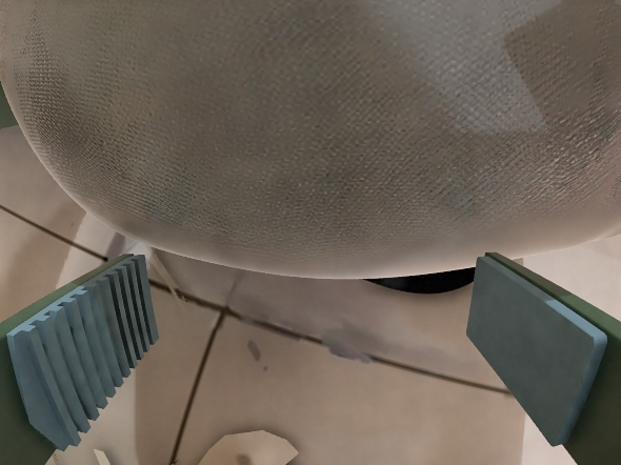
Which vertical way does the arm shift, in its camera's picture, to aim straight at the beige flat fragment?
down

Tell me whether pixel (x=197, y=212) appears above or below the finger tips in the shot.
above

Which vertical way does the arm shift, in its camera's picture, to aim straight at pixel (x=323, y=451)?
down

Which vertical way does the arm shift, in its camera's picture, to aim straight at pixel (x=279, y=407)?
down

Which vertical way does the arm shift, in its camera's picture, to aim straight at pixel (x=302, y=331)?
down

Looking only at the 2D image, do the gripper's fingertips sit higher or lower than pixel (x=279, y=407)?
higher

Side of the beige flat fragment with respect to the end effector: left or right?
left

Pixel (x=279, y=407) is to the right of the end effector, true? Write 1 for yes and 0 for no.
0

